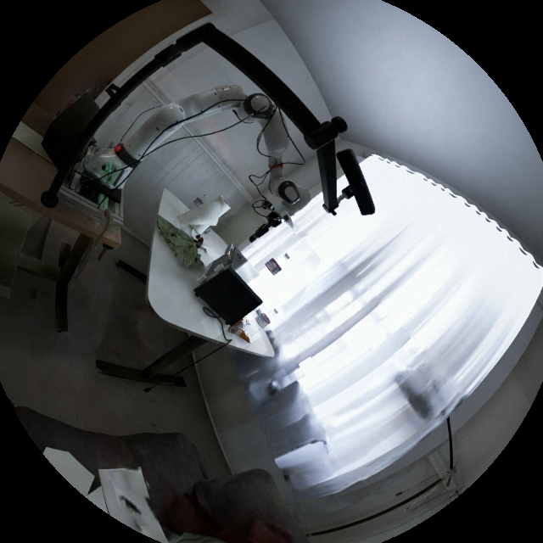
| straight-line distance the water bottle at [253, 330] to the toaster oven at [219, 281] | 318 mm |
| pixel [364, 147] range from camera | 1713 mm |
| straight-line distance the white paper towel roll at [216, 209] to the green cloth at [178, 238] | 452 mm |
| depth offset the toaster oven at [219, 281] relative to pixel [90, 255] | 309 mm |
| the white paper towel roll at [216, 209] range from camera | 1218 mm |
